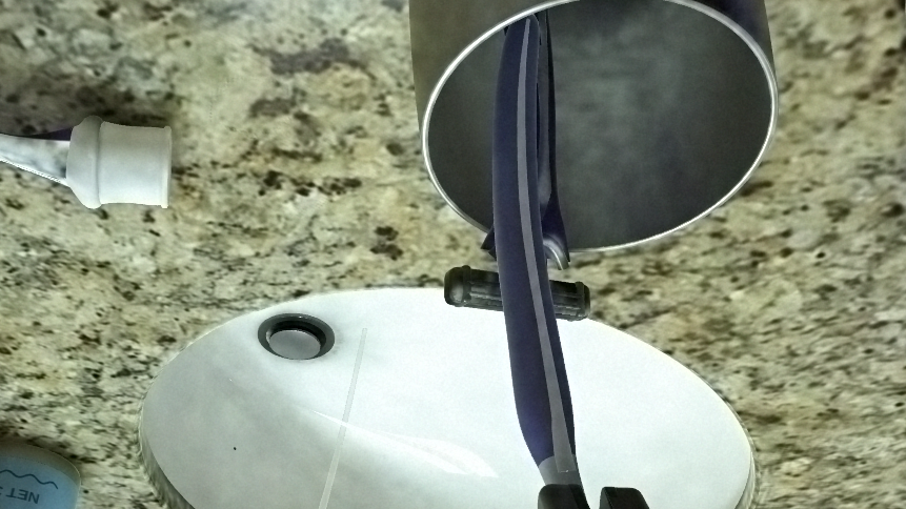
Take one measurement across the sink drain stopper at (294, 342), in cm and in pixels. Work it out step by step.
Actual span ≈ 3.7 cm
Opposite edges: (269, 342), (319, 342)
Apparent span = 319 − 269 = 50 px
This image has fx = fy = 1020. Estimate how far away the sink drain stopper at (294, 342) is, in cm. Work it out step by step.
Distance from the camera = focal length × actual span ÷ apparent span = 1020 × 3.7 ÷ 50 = 75.5 cm
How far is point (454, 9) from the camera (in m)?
0.217
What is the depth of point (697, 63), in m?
0.273
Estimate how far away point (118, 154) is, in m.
0.354
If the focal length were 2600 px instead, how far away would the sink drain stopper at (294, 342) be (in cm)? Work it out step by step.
Distance from the camera = focal length × actual span ÷ apparent span = 2600 × 3.7 ÷ 50 = 192.4 cm
